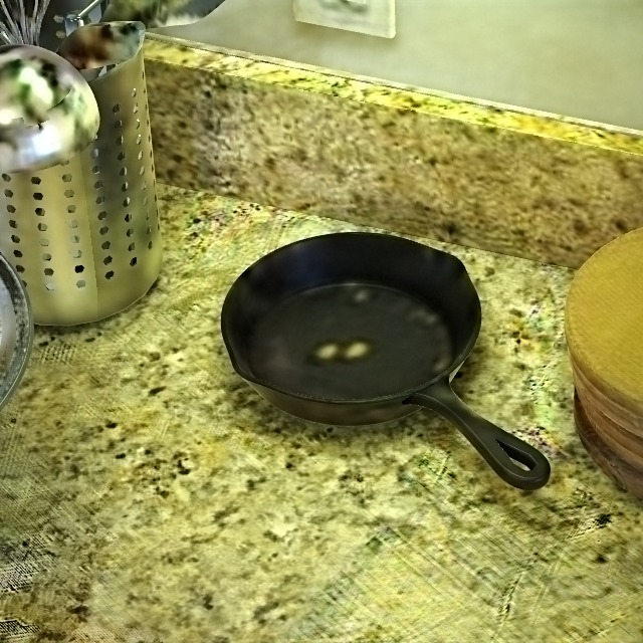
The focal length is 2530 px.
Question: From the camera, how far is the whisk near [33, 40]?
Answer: 1.49 m.

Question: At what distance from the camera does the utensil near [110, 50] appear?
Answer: 1.43 m.

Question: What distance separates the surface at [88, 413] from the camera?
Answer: 1.51 m.

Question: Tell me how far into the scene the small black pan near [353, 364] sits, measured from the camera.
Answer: 1.53 m.

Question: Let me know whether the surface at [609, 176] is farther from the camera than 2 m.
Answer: Nope.

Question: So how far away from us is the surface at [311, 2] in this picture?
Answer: 1.56 m.

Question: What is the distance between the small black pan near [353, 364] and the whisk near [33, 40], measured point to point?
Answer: 0.27 m.

